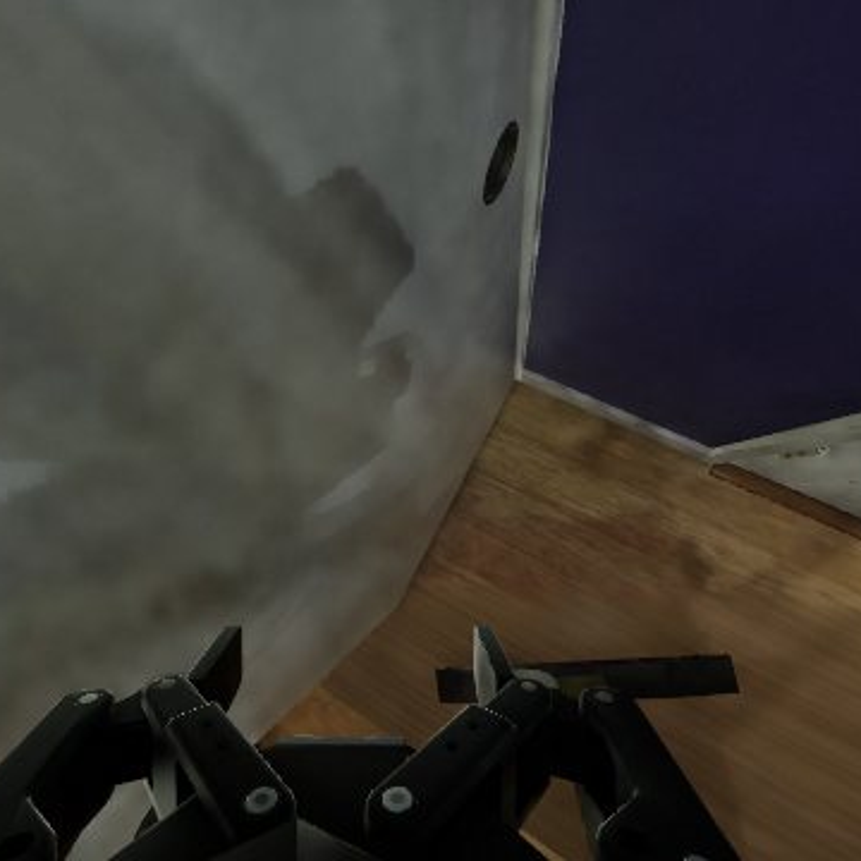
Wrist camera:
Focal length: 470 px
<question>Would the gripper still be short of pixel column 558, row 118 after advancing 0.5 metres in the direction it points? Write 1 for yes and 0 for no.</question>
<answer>0</answer>
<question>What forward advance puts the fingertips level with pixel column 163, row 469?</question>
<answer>approx. 0.009 metres</answer>
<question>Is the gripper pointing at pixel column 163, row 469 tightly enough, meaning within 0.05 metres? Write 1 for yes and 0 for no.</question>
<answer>0</answer>
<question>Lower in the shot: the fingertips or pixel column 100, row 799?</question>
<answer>pixel column 100, row 799</answer>
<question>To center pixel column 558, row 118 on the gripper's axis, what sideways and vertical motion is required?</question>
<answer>right by 0.156 metres; up by 0.341 metres</answer>
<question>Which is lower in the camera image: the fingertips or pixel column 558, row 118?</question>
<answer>the fingertips</answer>
